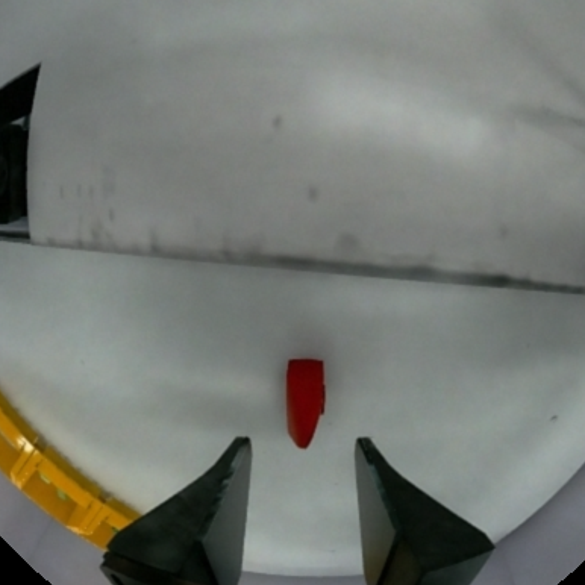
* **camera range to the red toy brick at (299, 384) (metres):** 0.138
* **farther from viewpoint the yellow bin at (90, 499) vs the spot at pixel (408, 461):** yellow bin at (90, 499)
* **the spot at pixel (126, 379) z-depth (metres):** 0.177
